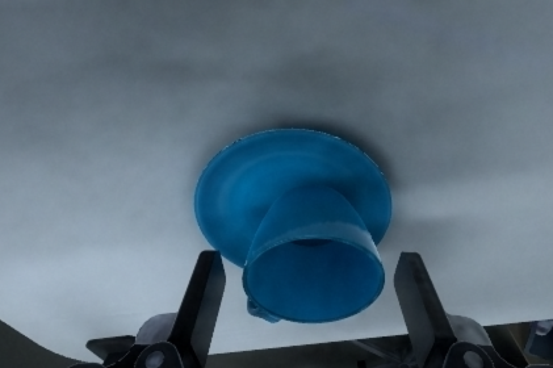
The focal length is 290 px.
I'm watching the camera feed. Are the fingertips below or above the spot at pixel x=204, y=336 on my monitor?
above
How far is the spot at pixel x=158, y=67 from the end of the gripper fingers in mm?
about 97 mm
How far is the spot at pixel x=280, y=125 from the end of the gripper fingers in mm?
about 56 mm
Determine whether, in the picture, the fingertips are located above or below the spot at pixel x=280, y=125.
below
